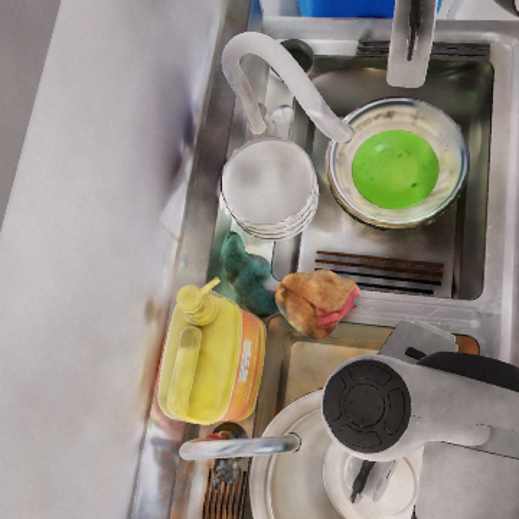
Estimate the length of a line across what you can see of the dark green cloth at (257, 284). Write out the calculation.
Physical span ≈ 12.9 cm
Edges: (226, 243), (277, 311)
Span in pixels = √((277 - 226)² + (311 - 243)²) = 85 px
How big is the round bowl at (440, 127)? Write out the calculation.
Physical span ≈ 23.2 cm
Edges: (329, 160), (467, 160)
Span in pixels = 467 - 329 = 138 px
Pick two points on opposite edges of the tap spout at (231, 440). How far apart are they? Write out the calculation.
Physical span ≈ 13.6 cm
Edges: (187, 442), (301, 437)
Span in pixels = √((301 - 187)² + (442 - 437)²) = 114 px
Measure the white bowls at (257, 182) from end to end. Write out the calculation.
Physical span ≈ 13.4 cm
Edges: (220, 182), (315, 182)
Span in pixels = 315 - 220 = 95 px
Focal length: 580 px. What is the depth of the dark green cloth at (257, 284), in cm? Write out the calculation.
Distance = focal length · physical span / span in pixels = 580 · 12.9 / 85 = 88.0 cm
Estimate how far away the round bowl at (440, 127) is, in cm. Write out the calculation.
Distance = focal length · physical span / span in pixels = 580 · 23.2 / 138 = 97.5 cm
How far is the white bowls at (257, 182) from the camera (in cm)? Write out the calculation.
Distance = focal length · physical span / span in pixels = 580 · 13.4 / 95 = 81.8 cm
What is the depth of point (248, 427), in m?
0.854
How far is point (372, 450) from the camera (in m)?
0.426
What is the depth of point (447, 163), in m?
1.014
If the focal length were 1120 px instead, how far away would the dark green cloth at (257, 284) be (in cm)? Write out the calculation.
Distance = focal length · physical span / span in pixels = 1120 · 12.9 / 85 = 170.0 cm
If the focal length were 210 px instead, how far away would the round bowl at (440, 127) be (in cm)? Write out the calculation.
Distance = focal length · physical span / span in pixels = 210 · 23.2 / 138 = 35.3 cm
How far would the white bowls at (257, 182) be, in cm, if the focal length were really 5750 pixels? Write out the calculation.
Distance = focal length · physical span / span in pixels = 5750 · 13.4 / 95 = 811.1 cm
